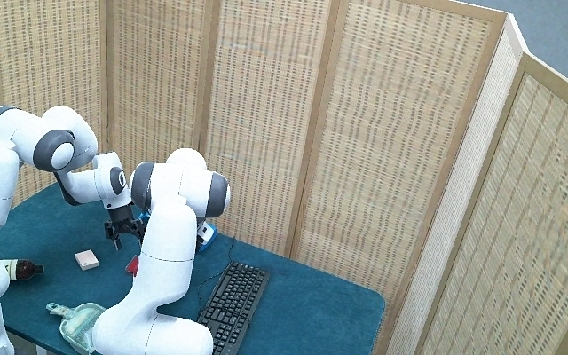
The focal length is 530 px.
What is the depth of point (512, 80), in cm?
124.0
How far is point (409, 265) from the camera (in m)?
2.10
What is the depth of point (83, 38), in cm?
216.7
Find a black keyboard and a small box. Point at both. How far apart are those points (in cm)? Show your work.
Black keyboard: pixel (246, 298), depth: about 174.8 cm
Small box: pixel (86, 262), depth: about 177.3 cm
Gap across the image: about 54.8 cm
Depth gap = 177.3 - 174.8 = 2.5 cm
Straight-line distance = sqrt(gap across the image^2 + depth gap^2) = sqrt(54.8^2 + 2.5^2) = 54.9 cm
